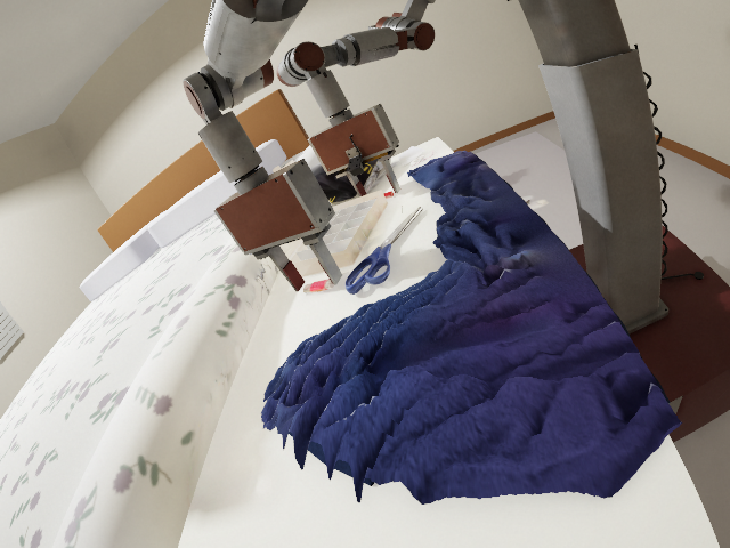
The estimated distance from point x=273, y=243 to the navy blue cloth at x=367, y=402 is 28 centimeters.
In this image, the depth of the navy blue cloth at x=367, y=402 is roughly 25 centimeters.
Point x=273, y=243 lies at roughly 46 centimeters from the camera.
The blue handled scissors at x=381, y=254 lies at roughly 48 centimeters from the camera.
